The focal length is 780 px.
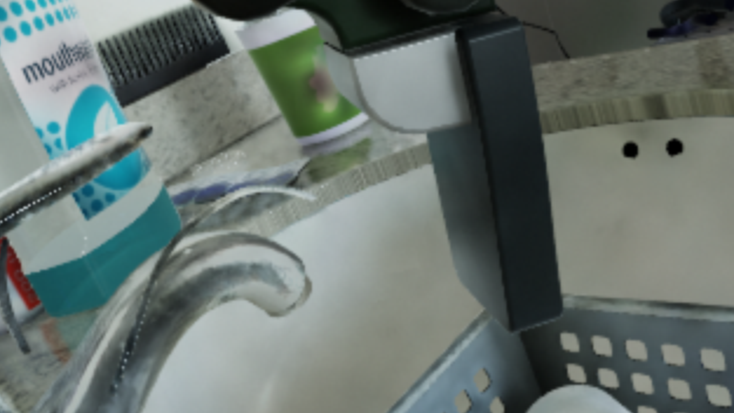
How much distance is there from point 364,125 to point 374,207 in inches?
4.83

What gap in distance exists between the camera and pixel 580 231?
0.506m

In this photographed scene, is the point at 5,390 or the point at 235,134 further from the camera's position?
the point at 235,134

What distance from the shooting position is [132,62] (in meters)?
0.733

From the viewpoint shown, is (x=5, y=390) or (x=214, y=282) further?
(x=5, y=390)

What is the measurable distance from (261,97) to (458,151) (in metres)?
0.732

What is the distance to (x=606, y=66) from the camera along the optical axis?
0.553 m

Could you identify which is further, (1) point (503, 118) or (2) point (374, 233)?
(2) point (374, 233)

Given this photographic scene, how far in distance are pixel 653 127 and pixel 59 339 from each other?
1.241 feet

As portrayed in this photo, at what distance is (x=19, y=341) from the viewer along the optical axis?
0.706 feet

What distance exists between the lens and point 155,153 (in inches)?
28.72

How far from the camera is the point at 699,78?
1.511 feet

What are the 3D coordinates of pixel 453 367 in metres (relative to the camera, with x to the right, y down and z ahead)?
(0.019, 0.036, 0.173)

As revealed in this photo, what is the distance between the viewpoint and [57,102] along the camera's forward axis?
466 mm

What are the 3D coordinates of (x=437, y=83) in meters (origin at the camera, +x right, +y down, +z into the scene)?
(0.008, -0.013, 0.086)

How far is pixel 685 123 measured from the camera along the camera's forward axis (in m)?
0.460

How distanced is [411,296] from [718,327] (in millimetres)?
384
